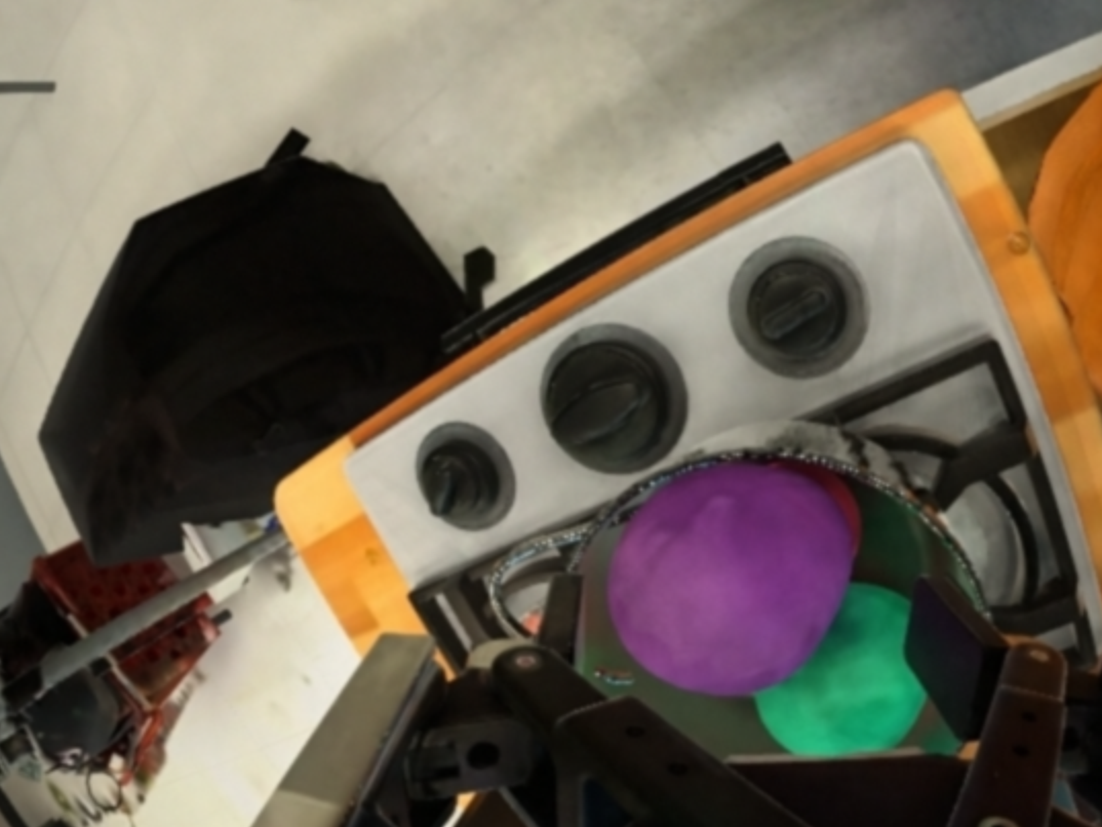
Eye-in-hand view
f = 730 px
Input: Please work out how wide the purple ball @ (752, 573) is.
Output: 57mm.
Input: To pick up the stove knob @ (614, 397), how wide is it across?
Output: 49mm.
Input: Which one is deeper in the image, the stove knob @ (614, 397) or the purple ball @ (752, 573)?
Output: The stove knob.
